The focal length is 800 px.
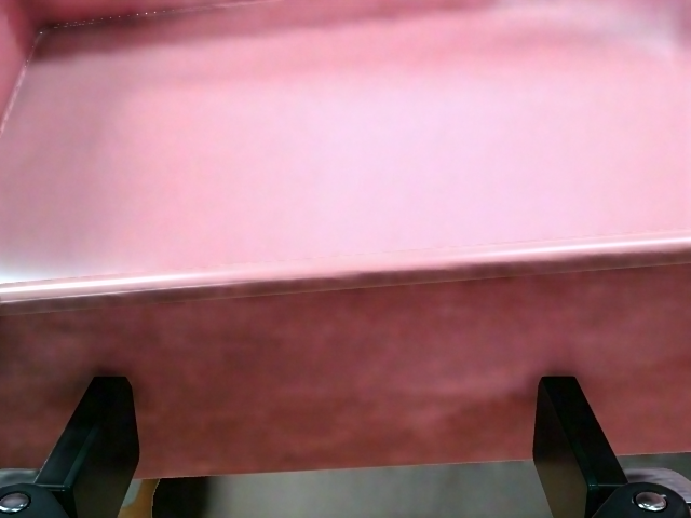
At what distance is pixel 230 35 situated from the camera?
337 millimetres

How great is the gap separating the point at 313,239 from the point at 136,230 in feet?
0.207

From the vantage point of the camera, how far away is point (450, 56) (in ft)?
1.006

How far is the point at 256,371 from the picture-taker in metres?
0.161

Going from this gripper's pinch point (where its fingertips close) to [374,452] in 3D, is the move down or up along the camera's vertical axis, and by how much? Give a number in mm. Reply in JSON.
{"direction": "down", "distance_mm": 20}

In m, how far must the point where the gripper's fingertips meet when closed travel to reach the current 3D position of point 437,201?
0.100

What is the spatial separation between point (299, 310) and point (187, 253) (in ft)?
0.437

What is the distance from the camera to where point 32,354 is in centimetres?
15.5

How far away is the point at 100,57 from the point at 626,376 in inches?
10.39

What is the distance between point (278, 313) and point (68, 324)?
0.038 metres

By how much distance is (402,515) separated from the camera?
35.1 cm

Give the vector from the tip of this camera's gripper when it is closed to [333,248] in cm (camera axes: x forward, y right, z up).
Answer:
(7.7, -0.2, 3.2)

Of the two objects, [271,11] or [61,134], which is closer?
[61,134]

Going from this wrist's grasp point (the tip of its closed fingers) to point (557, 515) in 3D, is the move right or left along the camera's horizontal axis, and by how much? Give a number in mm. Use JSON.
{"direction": "right", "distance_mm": 42}

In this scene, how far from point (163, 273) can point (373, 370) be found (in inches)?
1.97

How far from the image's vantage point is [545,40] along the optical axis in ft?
1.000

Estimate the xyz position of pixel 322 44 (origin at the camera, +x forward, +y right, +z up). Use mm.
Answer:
(323, -9, 87)

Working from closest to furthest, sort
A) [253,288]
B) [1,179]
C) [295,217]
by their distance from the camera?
[253,288] → [295,217] → [1,179]

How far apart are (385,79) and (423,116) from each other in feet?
0.086

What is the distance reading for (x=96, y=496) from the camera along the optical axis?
14.3 cm

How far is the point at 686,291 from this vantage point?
13.5cm

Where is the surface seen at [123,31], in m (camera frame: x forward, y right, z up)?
(0.350, -0.097, 0.100)

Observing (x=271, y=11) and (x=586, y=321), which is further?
(x=271, y=11)

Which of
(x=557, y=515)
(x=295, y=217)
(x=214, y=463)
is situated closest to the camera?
(x=557, y=515)

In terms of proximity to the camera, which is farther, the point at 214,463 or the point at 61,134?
the point at 61,134

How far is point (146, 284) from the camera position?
0.131m

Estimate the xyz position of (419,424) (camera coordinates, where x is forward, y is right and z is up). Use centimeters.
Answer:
(18.5, 1.7, -3.8)
